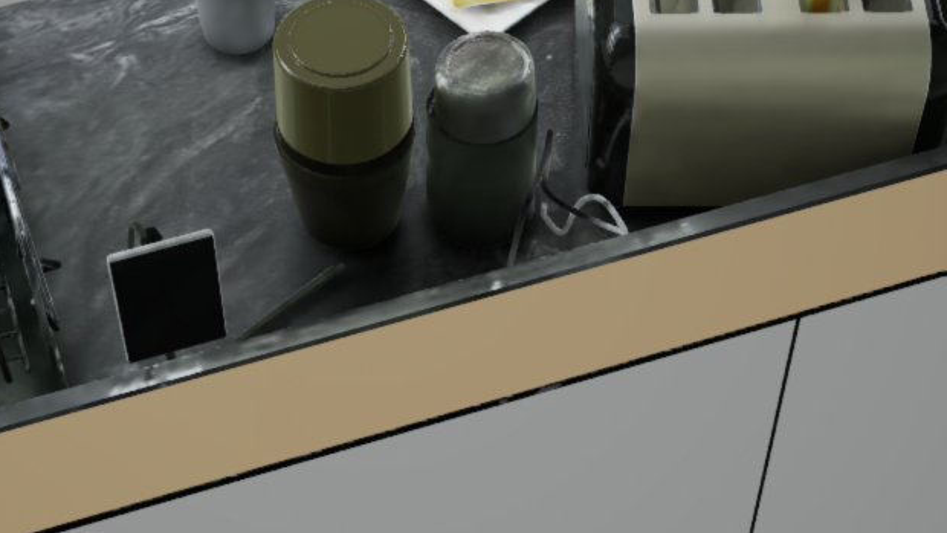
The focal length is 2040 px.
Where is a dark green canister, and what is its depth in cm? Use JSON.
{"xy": [481, 208], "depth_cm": 161.5}
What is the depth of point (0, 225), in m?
1.661
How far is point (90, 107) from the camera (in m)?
1.771
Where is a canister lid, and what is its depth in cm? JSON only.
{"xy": [491, 107], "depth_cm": 153.0}
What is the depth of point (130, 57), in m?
1.809
